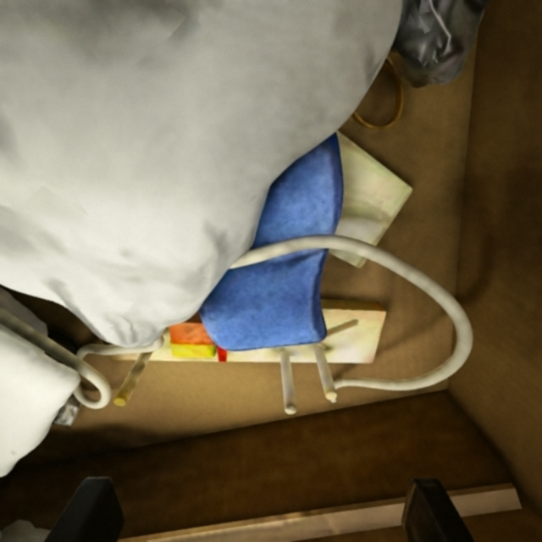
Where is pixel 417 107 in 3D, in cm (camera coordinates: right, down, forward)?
(7.6, -8.5, 13.0)

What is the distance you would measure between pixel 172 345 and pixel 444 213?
197mm

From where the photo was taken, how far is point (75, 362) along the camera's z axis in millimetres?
153

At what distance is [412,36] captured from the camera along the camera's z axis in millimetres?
82

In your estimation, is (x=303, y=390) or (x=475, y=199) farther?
(x=303, y=390)

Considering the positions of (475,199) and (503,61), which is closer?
(503,61)

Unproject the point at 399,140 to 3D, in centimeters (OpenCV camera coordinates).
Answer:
(7.0, -7.2, 13.6)

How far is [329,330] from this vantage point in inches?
7.09

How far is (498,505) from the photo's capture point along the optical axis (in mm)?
161

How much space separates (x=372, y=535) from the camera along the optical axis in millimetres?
164

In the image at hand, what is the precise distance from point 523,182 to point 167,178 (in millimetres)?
150

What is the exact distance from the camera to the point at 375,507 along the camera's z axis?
0.168 meters

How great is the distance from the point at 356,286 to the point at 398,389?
0.072 metres

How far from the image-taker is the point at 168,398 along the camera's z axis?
0.745 ft

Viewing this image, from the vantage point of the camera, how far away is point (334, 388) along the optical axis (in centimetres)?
15.4

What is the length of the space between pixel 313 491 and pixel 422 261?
0.627 ft

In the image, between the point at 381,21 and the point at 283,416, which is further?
the point at 283,416
